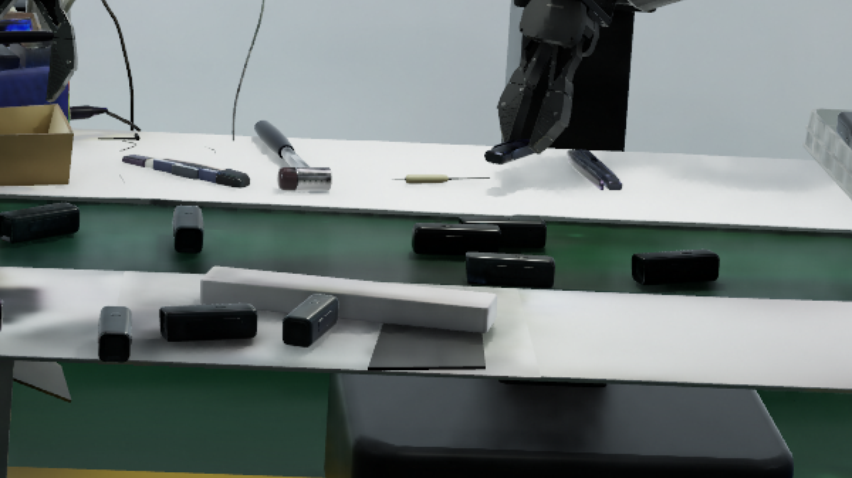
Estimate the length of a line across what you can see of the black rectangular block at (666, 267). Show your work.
Real size ≈ 9.7 cm
Opposite edges: (632, 270), (719, 264)
Size in the image = √((719 − 632)² + (270 − 264)²) = 87 px
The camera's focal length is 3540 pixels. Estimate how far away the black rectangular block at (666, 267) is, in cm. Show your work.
Depth = focal length × real size ÷ size in the image = 3540 × 9.7 ÷ 87 = 394.7 cm
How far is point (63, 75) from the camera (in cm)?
416.0
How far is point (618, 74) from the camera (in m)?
4.758
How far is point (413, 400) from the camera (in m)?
4.748
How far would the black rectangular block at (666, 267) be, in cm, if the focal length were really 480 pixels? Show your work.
Depth = focal length × real size ÷ size in the image = 480 × 9.7 ÷ 87 = 53.5 cm
